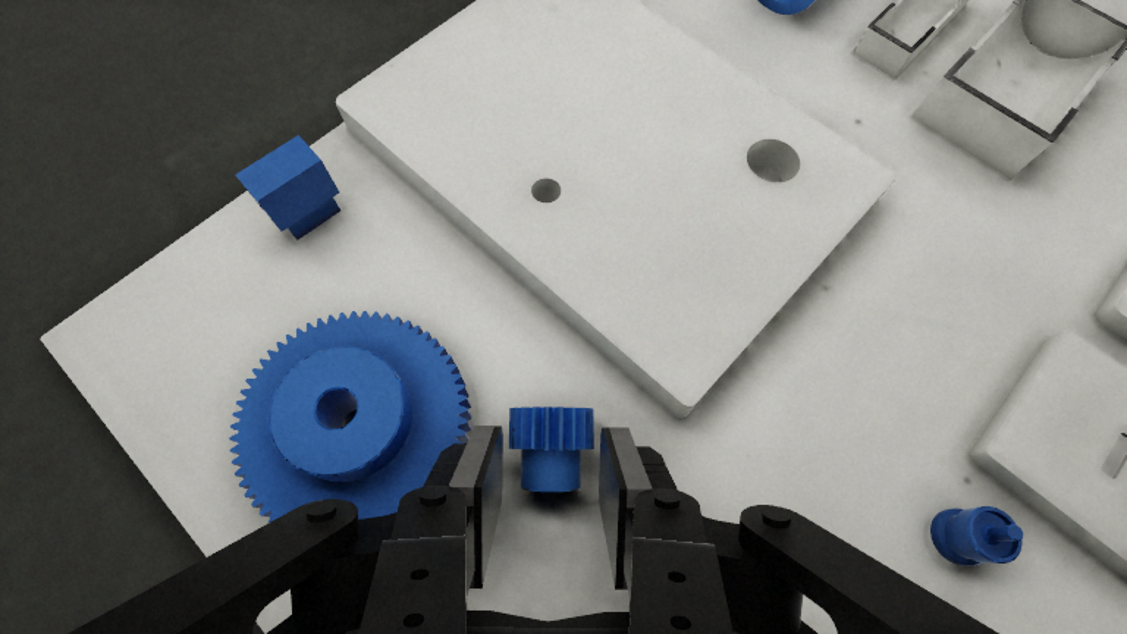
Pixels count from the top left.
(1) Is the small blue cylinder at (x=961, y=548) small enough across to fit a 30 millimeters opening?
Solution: Yep
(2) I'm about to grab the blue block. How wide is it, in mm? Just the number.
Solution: 21
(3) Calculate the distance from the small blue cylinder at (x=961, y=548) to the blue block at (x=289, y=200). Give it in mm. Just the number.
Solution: 203
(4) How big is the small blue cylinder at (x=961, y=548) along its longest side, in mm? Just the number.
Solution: 22
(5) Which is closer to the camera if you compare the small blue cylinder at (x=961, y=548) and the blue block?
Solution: small blue cylinder
